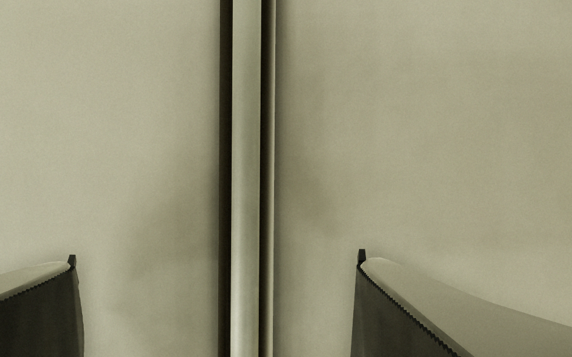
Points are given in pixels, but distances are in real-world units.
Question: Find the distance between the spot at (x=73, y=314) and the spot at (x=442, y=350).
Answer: 0.059m

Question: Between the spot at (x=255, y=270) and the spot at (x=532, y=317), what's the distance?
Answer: 0.055m

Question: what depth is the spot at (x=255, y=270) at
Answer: 0.123m

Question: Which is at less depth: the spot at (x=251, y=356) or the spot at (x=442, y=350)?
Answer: the spot at (x=442, y=350)

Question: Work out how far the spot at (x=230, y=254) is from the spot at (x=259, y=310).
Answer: 0.009m

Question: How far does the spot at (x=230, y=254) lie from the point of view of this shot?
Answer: 0.123m

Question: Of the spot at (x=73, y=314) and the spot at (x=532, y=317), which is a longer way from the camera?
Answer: the spot at (x=73, y=314)

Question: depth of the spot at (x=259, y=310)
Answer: 0.124m

